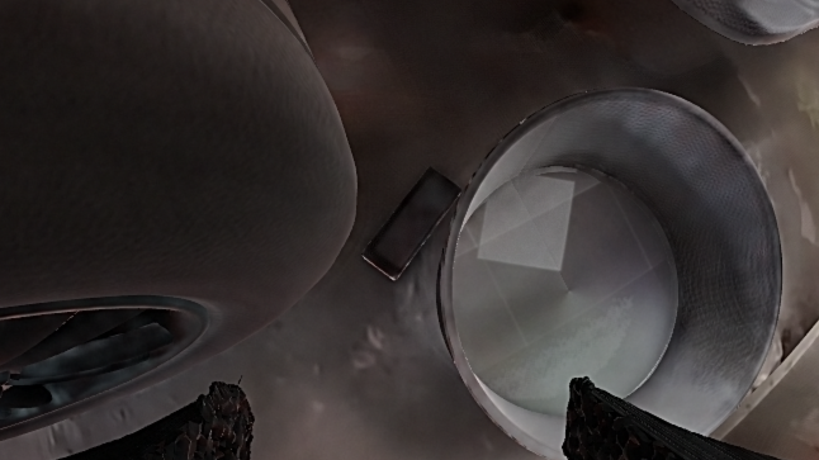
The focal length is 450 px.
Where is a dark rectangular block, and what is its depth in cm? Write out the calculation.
Pixel: (411, 226)
Edge pixels: (377, 268), (446, 177)
Apparent size = √((446 - 377)² + (268 - 177)²) = 114 px
Physical size ≈ 15.1 cm
Depth = focal length × physical size / apparent size = 450 × 15.1 / 114 = 59.6 cm
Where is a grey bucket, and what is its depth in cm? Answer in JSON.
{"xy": [686, 318], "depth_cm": 40.6}
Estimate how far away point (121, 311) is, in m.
0.217
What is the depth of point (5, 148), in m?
0.062
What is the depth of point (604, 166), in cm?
45.0
